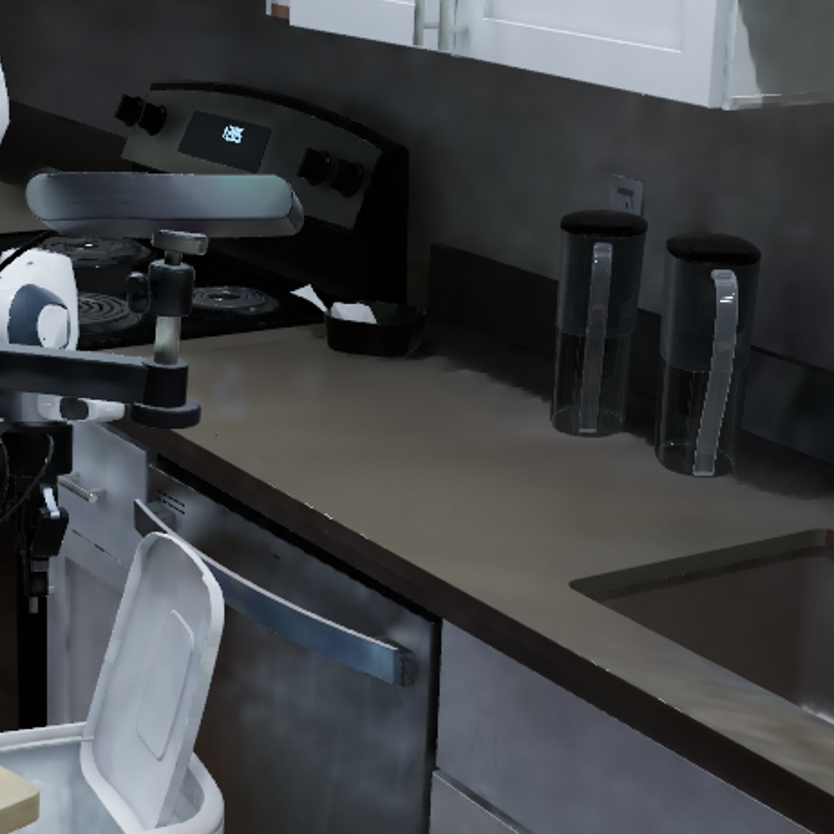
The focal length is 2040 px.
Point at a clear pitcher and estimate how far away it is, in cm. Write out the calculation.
Location: (715, 319)
Endpoints: (691, 475), (715, 233)
Apparent size = √((715 - 691)² + (475 - 233)²) = 243 px
Actual size ≈ 28.1 cm
Distance from the camera = focal length · actual size / apparent size = 2040 · 28.1 / 243 = 235.9 cm
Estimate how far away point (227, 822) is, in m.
2.436
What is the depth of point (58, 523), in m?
2.082
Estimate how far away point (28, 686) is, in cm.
285.4
